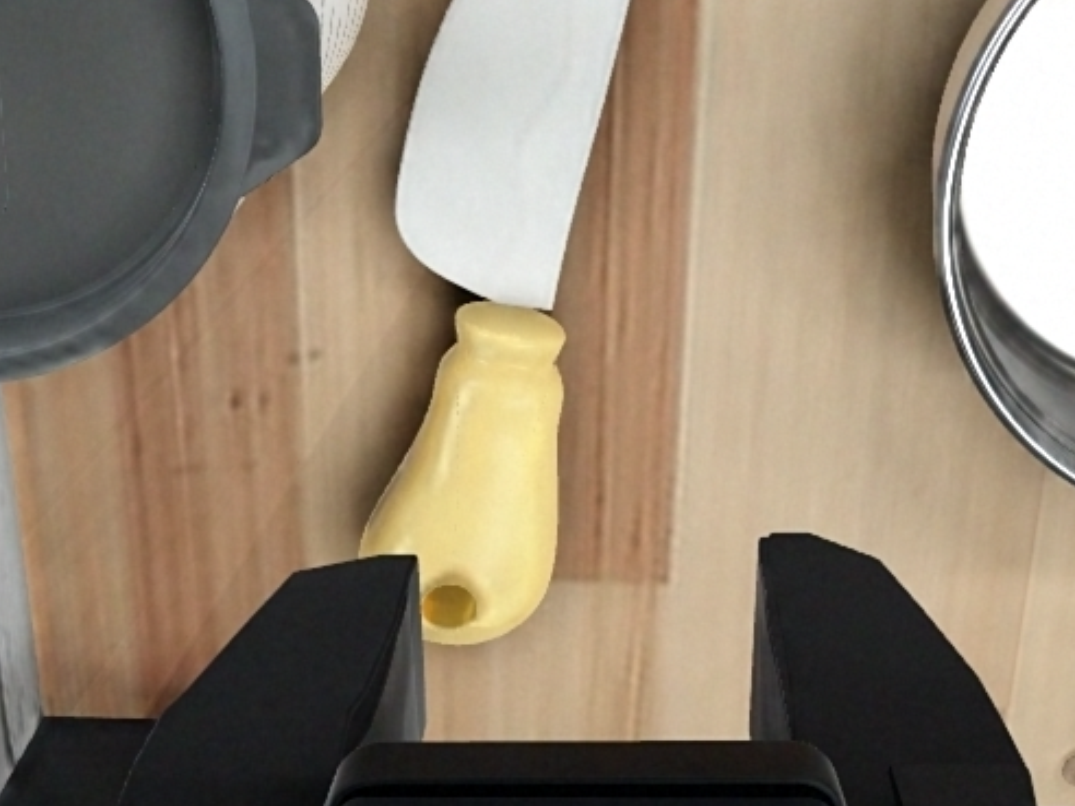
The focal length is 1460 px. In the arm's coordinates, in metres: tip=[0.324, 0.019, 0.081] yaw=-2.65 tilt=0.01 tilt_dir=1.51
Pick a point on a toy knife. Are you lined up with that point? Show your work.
Toy knife: at (473, 453)
Spot straight below the gripper: (586, 336)
Gap right in the picture ≈ -0.017 m
Gap up in the picture ≈ -0.013 m
Picture right, in the arm's axes = (cos(yaw), sin(yaw)) = (cos(-2.65), sin(-2.65)) = (-0.882, -0.472)
Picture up, in the arm's axes = (-sin(yaw), cos(yaw)) = (0.472, -0.882)
Move = gap right · picture right + gap up · picture up = -0.017 · (-0.882, -0.472) + (-0.013) · (0.472, -0.882) = (0.009, 0.019) m
Target = tip + move = (0.324, 0.019) + (0.009, 0.019) = (0.333, 0.038) m
Length of the move = √(0.009² + 0.019²) = 0.021 m
Lined up (within 0.02 m)? 0.021 ≥ 0.02, so no
